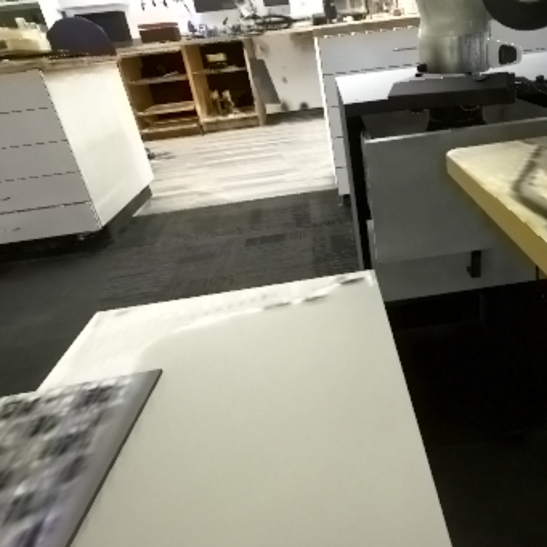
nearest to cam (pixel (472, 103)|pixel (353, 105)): Pixel (472, 103)
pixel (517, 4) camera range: 31.4 centimeters
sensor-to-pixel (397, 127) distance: 74.9 centimeters
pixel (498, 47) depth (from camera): 43.5 centimeters
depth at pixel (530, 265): 66.2 centimeters
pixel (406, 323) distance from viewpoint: 122.2 centimeters
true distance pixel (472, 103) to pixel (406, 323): 90.8 centimeters
